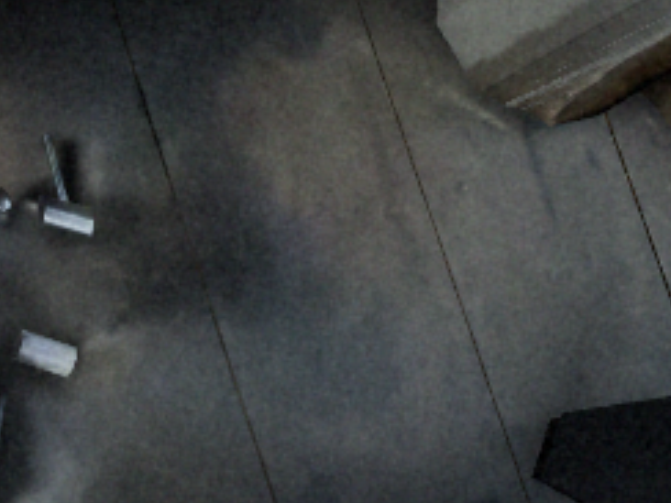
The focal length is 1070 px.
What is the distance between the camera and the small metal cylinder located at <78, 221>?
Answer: Maybe 62.7 centimetres.
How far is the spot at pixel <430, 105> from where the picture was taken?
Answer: 80.0 centimetres or so.
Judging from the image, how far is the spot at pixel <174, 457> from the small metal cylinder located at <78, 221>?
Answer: Around 15.4 centimetres, point to point.
